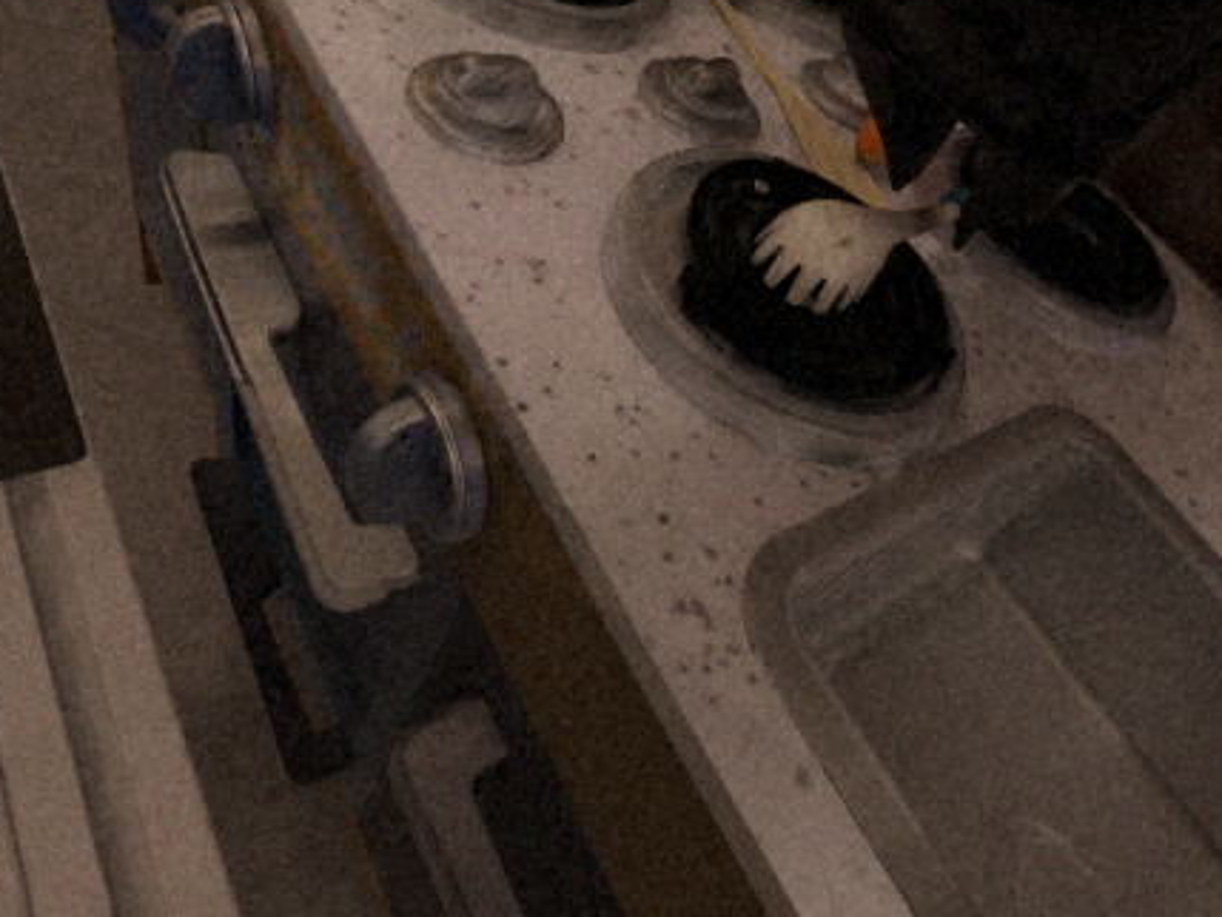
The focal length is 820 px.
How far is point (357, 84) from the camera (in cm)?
26.2
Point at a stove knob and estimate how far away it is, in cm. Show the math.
Position in the image: (511, 81)
Edge pixels: (433, 88), (543, 96)
Apparent size = sqrt((543 - 433)**2 + (96 - 88)**2) = 110 px
Physical size ~ 3.6 cm
Depth = focal length * physical size / apparent size = 820 * 3.6 / 110 = 26.8 cm
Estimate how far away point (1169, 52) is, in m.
0.18
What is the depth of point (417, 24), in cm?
29.4
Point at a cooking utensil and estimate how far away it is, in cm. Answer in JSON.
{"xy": [827, 234], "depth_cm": 23.6}
